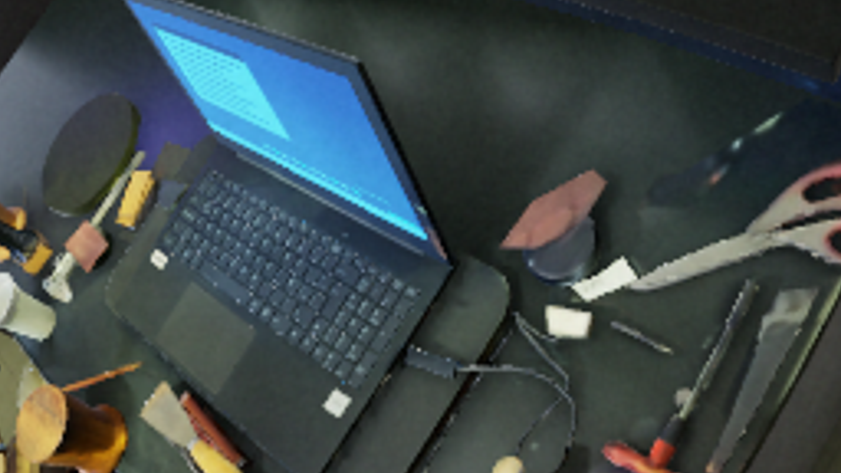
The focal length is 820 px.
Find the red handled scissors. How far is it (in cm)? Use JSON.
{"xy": [688, 267], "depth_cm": 63.9}
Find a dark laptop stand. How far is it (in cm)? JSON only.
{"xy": [369, 464], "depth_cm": 69.3}
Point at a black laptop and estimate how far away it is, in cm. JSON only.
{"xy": [284, 195], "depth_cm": 86.6}
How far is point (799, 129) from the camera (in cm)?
64.0
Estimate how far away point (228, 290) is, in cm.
84.7
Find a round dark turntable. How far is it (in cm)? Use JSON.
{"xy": [90, 175], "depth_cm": 110.2}
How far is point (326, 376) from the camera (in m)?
0.74
